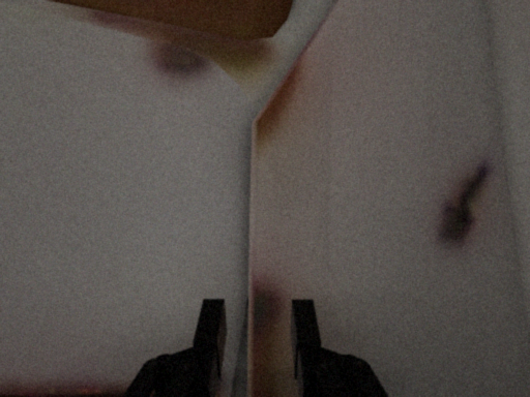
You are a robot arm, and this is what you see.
**up or down, gripper frame, gripper line to pixel (x=143, y=361), how far
(in centimeters) Roughly is fine.**
down: 6 cm

**Could you estimate how far pixel (x=500, y=333) is from the fingertips of the gripper? (in centimeters) Roughly is fine.**
16 cm

**How do I reposition the tool tip sideways and up or down so it's aimed at pixel (x=122, y=50)? (in centimeters) Roughly is fine.**
left: 7 cm, up: 9 cm

**What is the lateral distance, with direction, from the gripper tips to pixel (x=143, y=361)? (in centimeters) Roughly is fine.**
left: 7 cm

**Robot, how far forward along the approach axis is pixel (x=122, y=50) from your fingertips? (in centimeters) Roughly is fine.**
9 cm

**Going 1.5 cm along the direction the fingers point: short of pixel (x=143, y=361) still? (Y/N)**
Y

